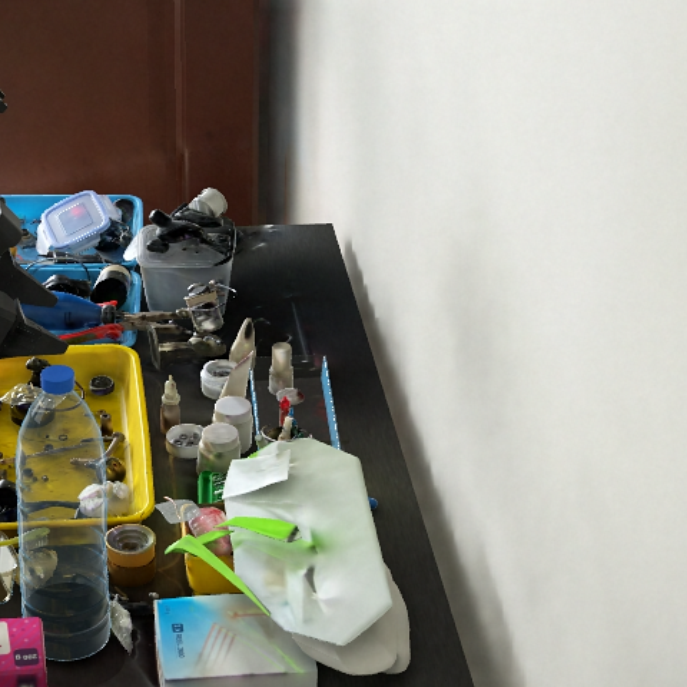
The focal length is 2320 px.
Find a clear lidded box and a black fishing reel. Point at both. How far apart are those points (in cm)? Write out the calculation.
Clear lidded box: at (88, 211), depth ≈ 302.9 cm
Black fishing reel: at (206, 203), depth ≈ 289.9 cm
Gap in the image plane ≈ 16.1 cm
Depth gap = 302.9 - 289.9 = 13.0 cm
Distance = √(gap in the image plane² + depth gap²) = √(16.1² + 13.0²) = 20.7 cm
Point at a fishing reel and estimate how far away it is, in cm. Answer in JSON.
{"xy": [203, 307], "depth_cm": 278.3}
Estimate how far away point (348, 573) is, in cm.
229.5
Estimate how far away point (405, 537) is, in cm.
250.3
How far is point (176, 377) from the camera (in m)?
2.776
